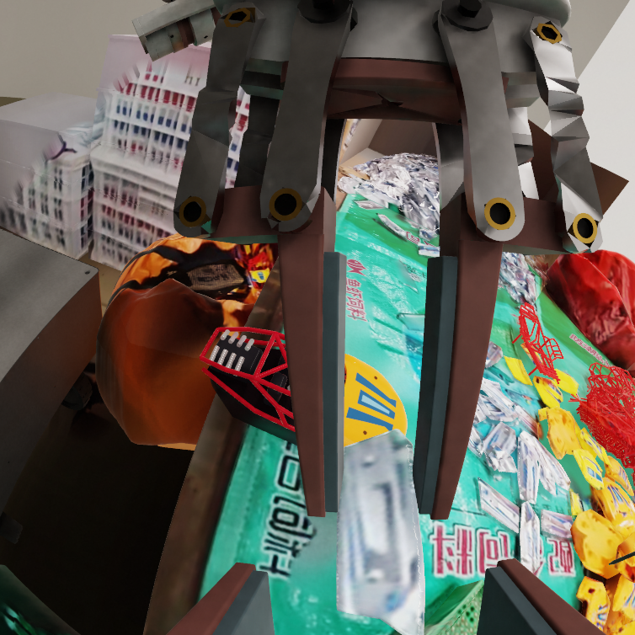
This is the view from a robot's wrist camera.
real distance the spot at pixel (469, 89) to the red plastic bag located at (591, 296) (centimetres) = 64.9
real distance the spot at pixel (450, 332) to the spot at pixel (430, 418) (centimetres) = 1.9
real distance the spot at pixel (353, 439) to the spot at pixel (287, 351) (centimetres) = 12.1
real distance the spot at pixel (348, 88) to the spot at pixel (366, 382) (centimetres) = 16.0
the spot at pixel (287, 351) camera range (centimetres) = 7.0
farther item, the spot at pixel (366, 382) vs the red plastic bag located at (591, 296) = red plastic bag located at (591, 296)
